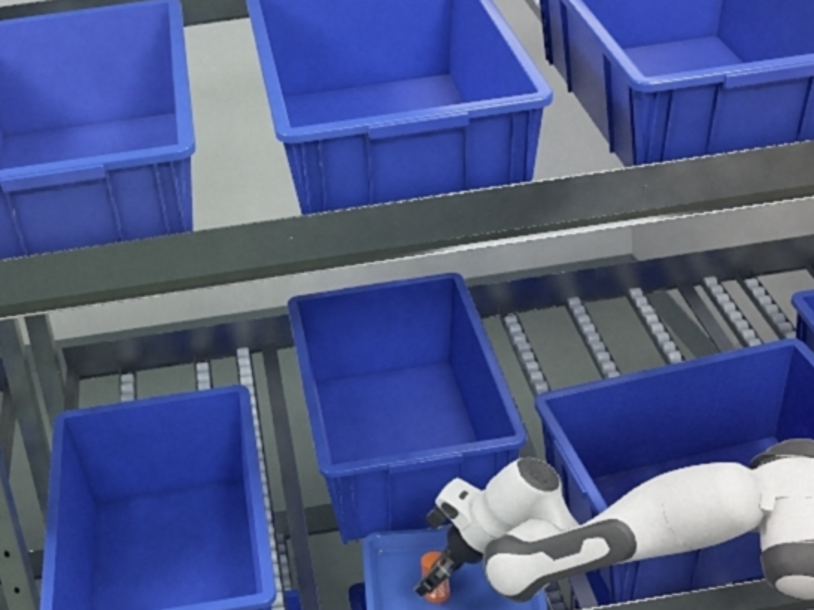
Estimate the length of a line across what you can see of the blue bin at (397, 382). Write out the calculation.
Physical size ≈ 36.8 cm
Opposite edges: (310, 422), (505, 383)
Apparent size = sqrt((505 - 310)^2 + (422 - 383)^2) = 199 px
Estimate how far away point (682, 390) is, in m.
2.218
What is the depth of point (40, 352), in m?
2.561
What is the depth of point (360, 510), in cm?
216.2
